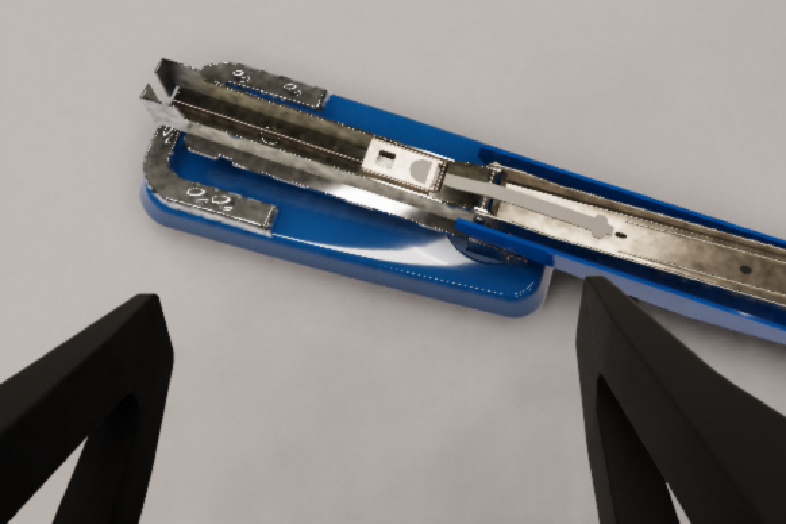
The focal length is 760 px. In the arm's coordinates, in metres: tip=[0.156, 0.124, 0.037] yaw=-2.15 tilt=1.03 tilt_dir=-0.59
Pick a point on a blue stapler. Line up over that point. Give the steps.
Blue stapler: at (459, 231)
Going straight down, the gripper lands at: (396, 423)
Error right in the picture: about 0.019 m
Error up in the picture: about 0.053 m
Picture right, in the arm's axes = (cos(yaw), sin(yaw)) = (cos(-2.15), sin(-2.15)) = (-0.547, -0.837)
Picture up, in the arm's axes = (-sin(yaw), cos(yaw)) = (0.837, -0.547)
Move = error right * picture right + error up * picture up = 0.019 * (-0.547, -0.837) + 0.053 * (0.837, -0.547) = (0.034, -0.045) m
New position = tip + move = (0.156, 0.124) + (0.034, -0.045) = (0.190, 0.079) m
Distance to move = sqrt(0.034^2 + (-0.045)^2) = 0.056 m
Lined up before moving (within 0.02 m)? 0.056 >= 0.02, so no
